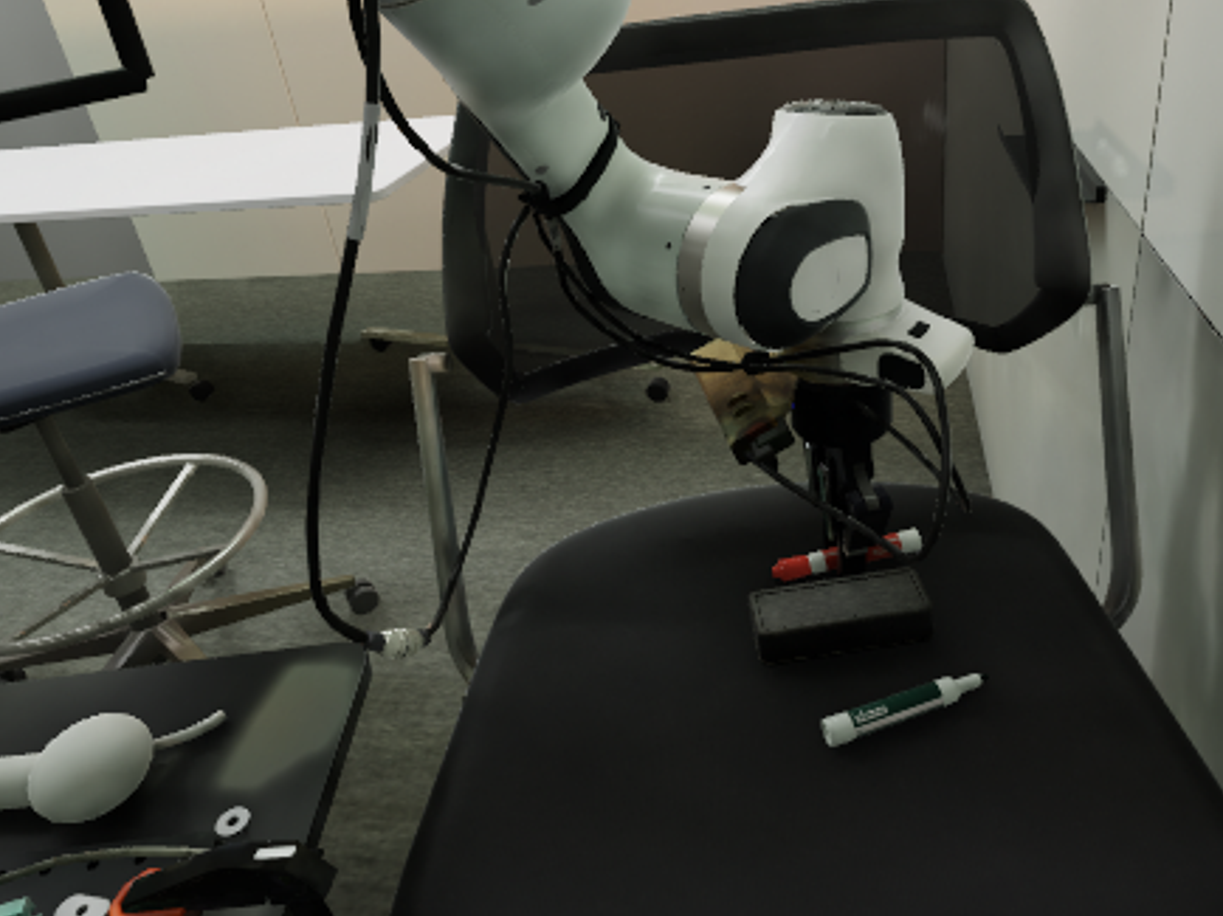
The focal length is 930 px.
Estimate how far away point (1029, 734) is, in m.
0.585
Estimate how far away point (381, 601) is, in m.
1.970
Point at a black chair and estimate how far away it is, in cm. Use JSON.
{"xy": [587, 914], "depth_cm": 51.5}
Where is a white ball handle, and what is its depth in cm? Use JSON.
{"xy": [52, 782], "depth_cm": 50.2}
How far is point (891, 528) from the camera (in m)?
0.793
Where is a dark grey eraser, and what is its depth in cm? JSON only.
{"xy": [781, 641], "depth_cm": 65.3}
